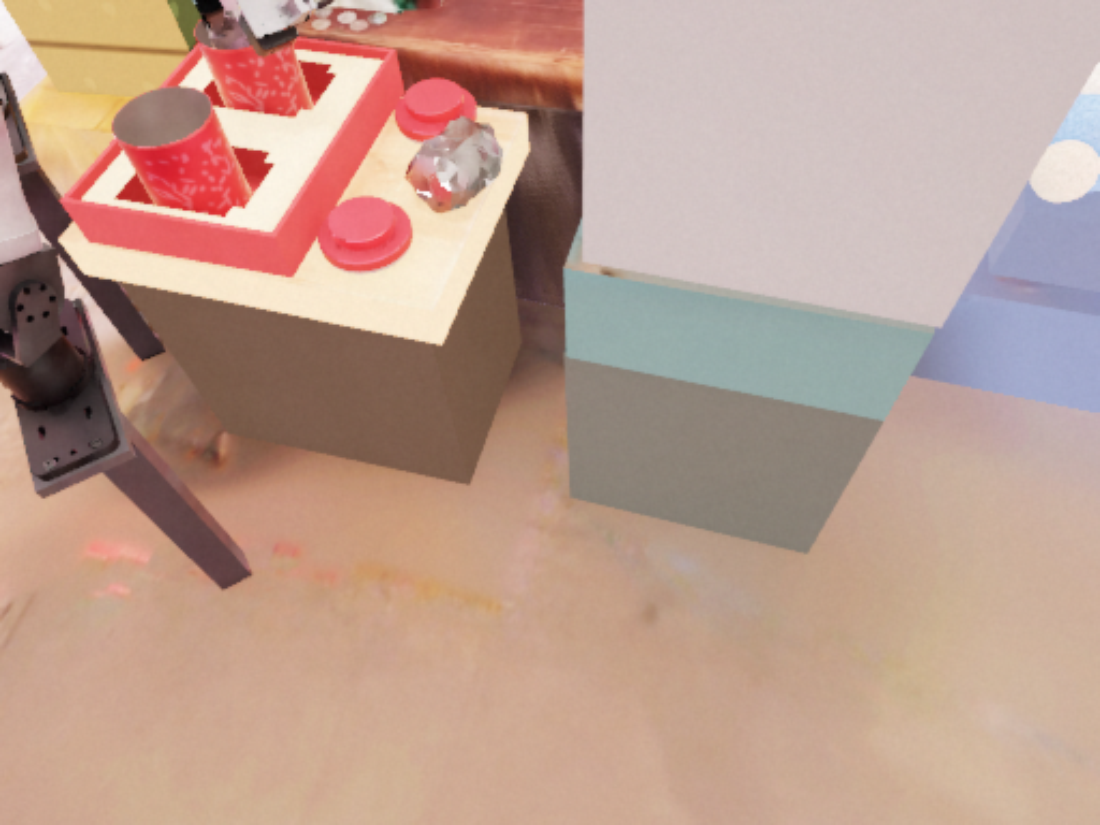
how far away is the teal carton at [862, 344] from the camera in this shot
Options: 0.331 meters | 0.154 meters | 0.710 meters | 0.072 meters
0.710 meters
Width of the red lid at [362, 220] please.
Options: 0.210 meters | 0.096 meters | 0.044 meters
0.096 meters
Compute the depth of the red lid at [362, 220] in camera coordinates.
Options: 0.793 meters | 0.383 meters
0.793 meters
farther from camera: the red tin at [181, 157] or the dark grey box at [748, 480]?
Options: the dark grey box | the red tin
the dark grey box
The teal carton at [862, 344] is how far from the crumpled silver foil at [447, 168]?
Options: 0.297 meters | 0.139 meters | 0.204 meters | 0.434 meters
0.434 meters
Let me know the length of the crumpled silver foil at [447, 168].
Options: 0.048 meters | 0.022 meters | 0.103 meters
0.103 meters
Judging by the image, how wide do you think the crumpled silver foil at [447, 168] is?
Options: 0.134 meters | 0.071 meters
0.071 meters
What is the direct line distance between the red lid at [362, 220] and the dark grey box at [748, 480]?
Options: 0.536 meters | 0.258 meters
0.536 meters
